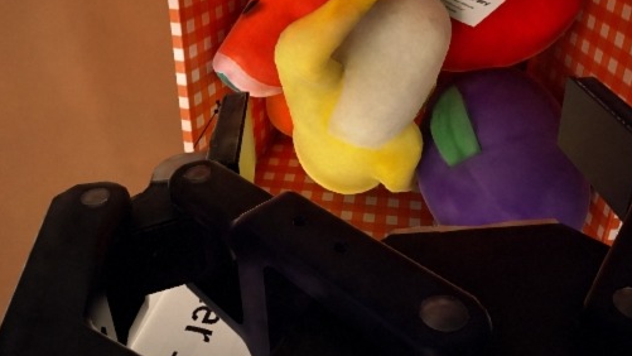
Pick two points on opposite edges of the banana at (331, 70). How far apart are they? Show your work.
True size ≈ 6.0 cm
Edges: (275, 57), (431, 95)
Apparent size = √((431 − 275)² + (95 − 57)²) = 161 px
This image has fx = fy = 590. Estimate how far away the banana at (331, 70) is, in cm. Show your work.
Distance from the camera = focal length × true size / apparent size = 590 × 6.0 / 161 = 22.0 cm
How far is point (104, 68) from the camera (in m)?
0.304
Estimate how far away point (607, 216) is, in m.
0.231
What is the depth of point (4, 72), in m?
0.283
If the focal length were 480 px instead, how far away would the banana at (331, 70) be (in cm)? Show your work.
Distance from the camera = focal length × true size / apparent size = 480 × 6.0 / 161 = 17.9 cm
